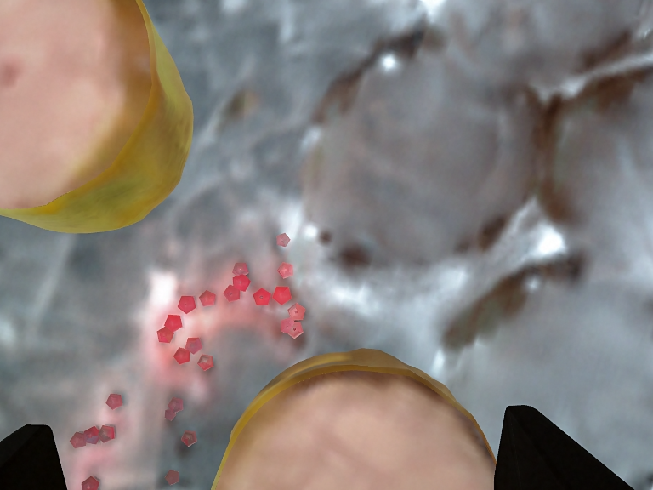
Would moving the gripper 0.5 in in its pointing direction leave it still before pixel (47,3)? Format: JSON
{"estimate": true}
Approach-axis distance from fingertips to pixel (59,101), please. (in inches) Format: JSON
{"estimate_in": 1.0}
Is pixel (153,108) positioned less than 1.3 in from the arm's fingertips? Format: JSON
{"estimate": false}
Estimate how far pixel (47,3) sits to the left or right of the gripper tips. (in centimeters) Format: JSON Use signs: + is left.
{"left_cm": 3.1}
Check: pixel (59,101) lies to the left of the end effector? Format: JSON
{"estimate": true}
